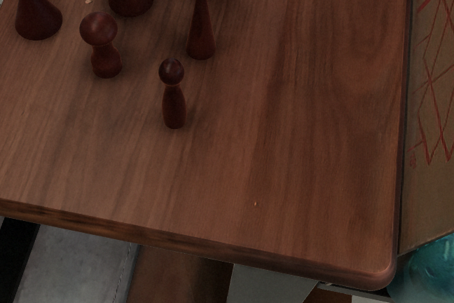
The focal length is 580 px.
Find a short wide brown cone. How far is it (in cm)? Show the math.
Location: (37, 20)
Edges: (14, 20), (62, 20)
Span in the image = 62 - 14 = 48 px
True span ~ 3.8 cm
Distance = focal length * true span / span in the image = 580 * 3.8 / 48 = 45.9 cm
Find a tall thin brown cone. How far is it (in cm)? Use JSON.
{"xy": [195, 45], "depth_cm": 45.6}
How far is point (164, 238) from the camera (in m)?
0.41
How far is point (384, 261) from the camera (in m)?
0.39
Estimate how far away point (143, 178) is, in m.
0.42
